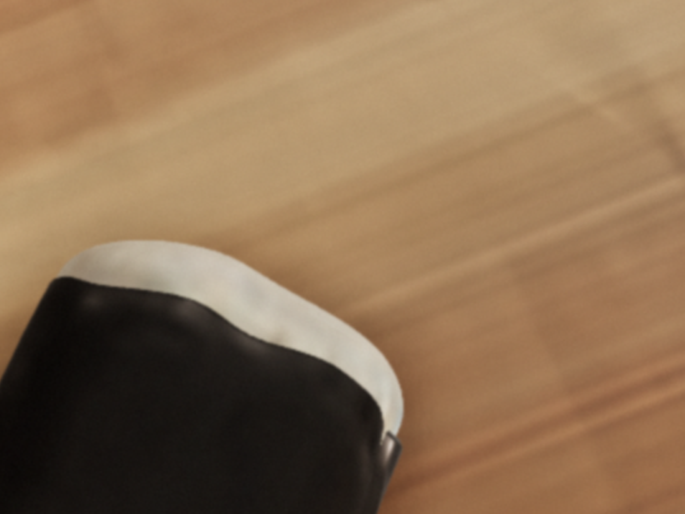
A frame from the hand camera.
The estimated depth of point [7, 445] from the camera is 0.15 m.
The estimated distance from point [316, 465] to point [177, 447] is 0.01 m.
Point [316, 465] is at a depth of 0.14 m.
Relative to the camera, point [177, 447] sits at a depth of 0.14 m.
Point [175, 434] lies at roughly 0.14 m from the camera.
The distance from the camera to point [349, 383] comes out to 0.15 m.
Along the camera's viewing axis, point [364, 369] is 0.15 m out.
Point [369, 381] lies at roughly 0.15 m from the camera.
